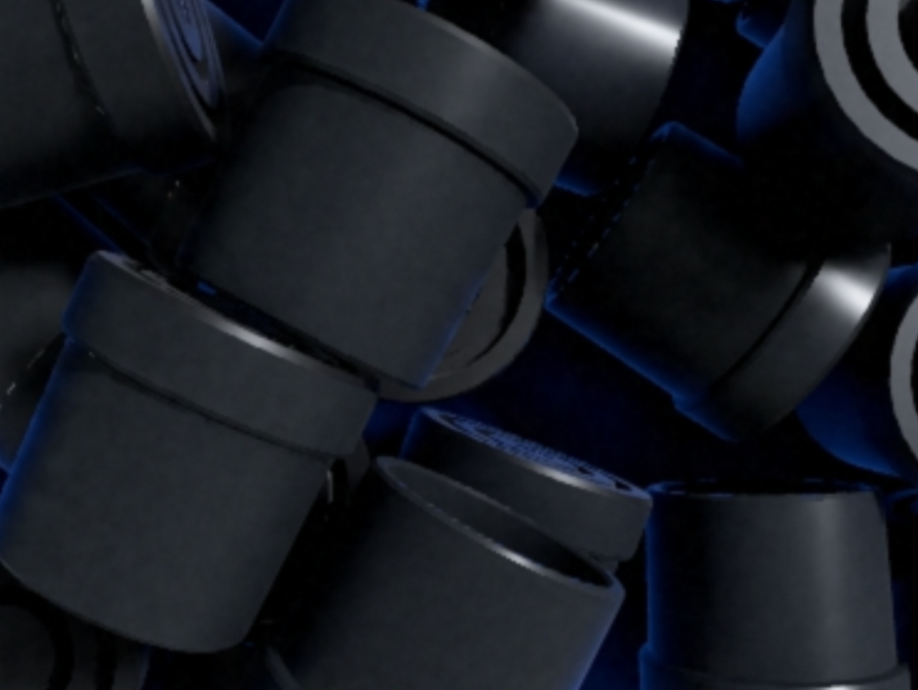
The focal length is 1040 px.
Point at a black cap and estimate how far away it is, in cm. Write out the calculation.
Pixel: (338, 197)
Endpoints: (291, 332), (454, 24)
Span in the image = √((454 − 291)² + (332 − 24)²) = 348 px
Physical span ≈ 3.0 cm
Depth = focal length × physical span / span in the image = 1040 × 3.0 / 348 = 9.0 cm
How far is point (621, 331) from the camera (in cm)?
13.2
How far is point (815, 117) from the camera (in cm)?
10.1
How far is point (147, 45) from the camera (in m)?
0.094
